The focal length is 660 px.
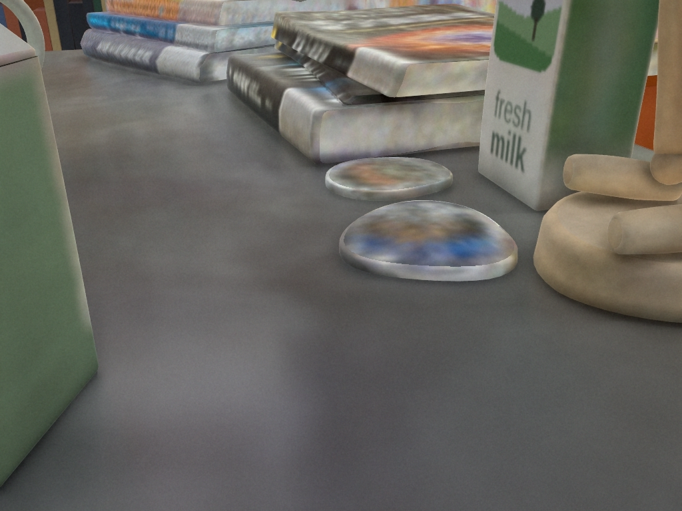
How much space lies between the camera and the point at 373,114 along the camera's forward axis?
0.309m

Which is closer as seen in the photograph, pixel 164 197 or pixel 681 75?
pixel 681 75

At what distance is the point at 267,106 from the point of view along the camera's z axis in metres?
0.378

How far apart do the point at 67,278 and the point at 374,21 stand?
1.259ft

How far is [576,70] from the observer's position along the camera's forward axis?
0.759 ft

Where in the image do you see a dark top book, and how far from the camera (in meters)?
(461, 39), 0.389 meters

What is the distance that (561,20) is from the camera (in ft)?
0.736

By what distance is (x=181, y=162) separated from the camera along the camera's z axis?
1.053ft

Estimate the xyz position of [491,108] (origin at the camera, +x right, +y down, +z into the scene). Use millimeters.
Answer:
(64, -62, 278)

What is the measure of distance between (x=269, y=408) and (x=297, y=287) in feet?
0.191

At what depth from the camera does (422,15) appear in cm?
49.1

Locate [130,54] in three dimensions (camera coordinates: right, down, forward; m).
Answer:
(-0.182, -0.175, 0.574)

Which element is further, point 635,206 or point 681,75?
point 635,206

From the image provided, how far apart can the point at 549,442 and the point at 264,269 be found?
10.6 cm

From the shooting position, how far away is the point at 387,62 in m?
0.312

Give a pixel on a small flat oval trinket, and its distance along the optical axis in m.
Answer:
(383, 172), 0.287 m

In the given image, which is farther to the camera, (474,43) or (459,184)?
(474,43)

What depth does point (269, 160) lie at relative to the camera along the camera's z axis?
0.322 meters

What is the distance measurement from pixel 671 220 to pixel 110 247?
174 mm
